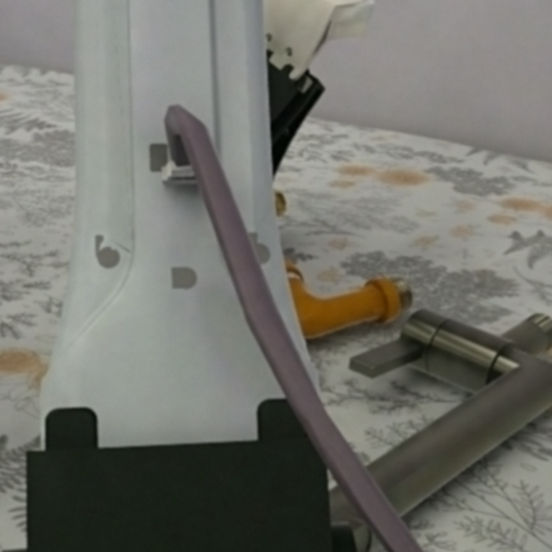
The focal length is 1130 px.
> what is the distance from camera to the surface at column 50, row 51 minus the distance to the orange water faucet located at column 382, row 295
Along the optical axis, the surface at column 50, row 51 is offset behind the orange water faucet located at column 382, row 295 by 58.4 cm.
> Find the distance between the grey metal faucet located at column 442, row 344 and the camera.
Looking through the camera, the grey metal faucet located at column 442, row 344 is about 59.9 cm away.
> Do you think the surface at column 473, row 114 or the surface at column 93, row 254 is closer to the camera?
Between the surface at column 473, row 114 and the surface at column 93, row 254, the one more in the foreground is the surface at column 93, row 254.
> How far away from the viewer does the surface at column 89, row 467 sit?
Measured from the camera, the surface at column 89, row 467 is 24.4 cm away.
> i need the depth for the surface at column 53, row 244
The surface at column 53, row 244 has a depth from the camera of 79.8 cm.
> Identify whichever of the surface at column 49, row 423 and the surface at column 418, row 199 lies farther from the camera.
Of the surface at column 49, row 423 and the surface at column 418, row 199, the more distant from the viewpoint is the surface at column 418, row 199.
> Could you tell me how far apart the orange water faucet located at column 382, row 295 and the grey metal faucet located at column 442, row 344 really are?
The distance separating the orange water faucet located at column 382, row 295 and the grey metal faucet located at column 442, row 344 is roughly 8.0 cm.
